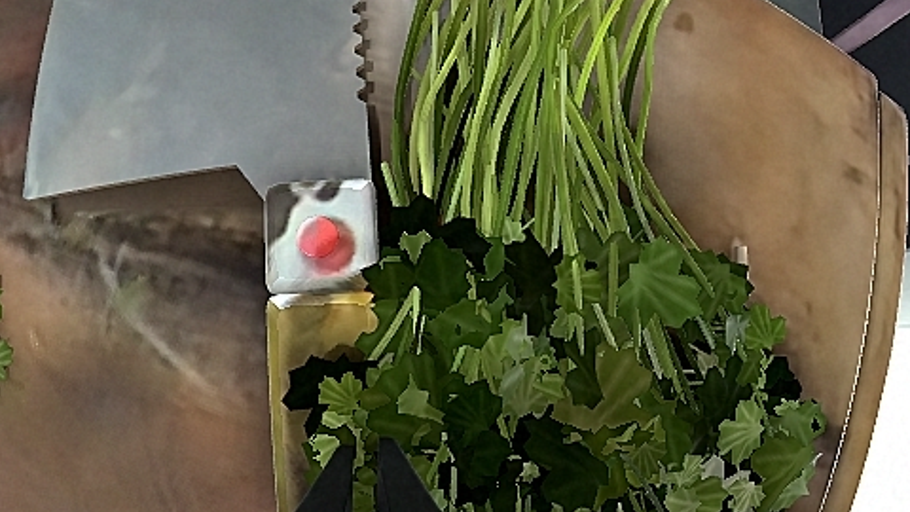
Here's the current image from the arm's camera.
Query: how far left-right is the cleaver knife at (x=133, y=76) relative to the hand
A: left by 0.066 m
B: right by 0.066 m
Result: A
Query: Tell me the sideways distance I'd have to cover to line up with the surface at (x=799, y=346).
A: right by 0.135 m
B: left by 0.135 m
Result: A
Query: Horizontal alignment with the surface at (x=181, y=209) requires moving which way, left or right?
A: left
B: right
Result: A
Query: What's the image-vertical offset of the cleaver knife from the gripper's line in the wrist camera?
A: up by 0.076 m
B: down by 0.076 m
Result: A
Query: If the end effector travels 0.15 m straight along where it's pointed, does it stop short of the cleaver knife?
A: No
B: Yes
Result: A
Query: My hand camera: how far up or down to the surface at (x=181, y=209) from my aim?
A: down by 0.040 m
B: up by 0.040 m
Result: B
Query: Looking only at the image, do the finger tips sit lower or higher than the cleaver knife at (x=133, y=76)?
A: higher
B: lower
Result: B
